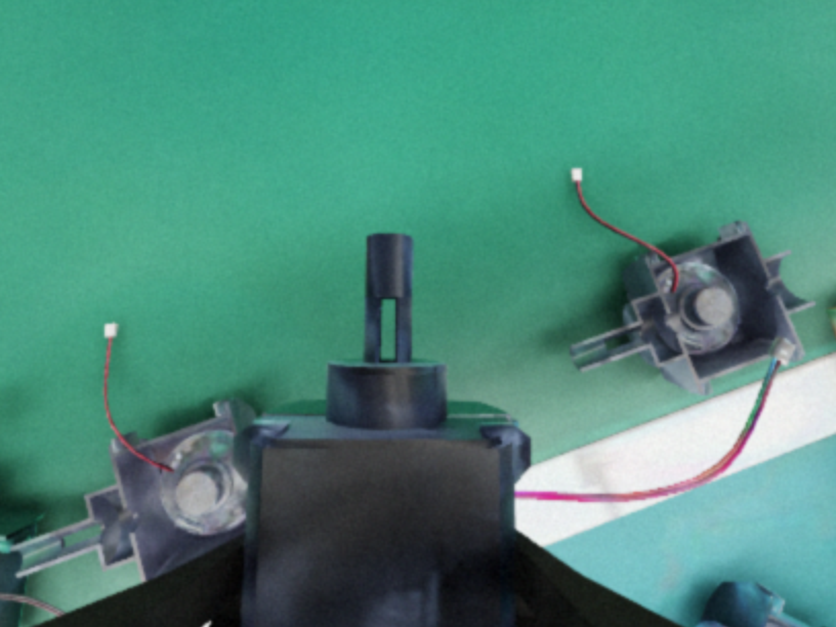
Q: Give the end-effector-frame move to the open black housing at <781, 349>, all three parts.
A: Right by 118 mm / up by 45 mm / forward by 26 mm.
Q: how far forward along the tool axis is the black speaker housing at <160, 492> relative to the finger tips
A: Roughly 100 mm.
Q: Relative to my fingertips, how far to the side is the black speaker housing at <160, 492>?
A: Left by 116 mm.
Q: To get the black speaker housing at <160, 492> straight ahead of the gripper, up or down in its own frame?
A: Down.
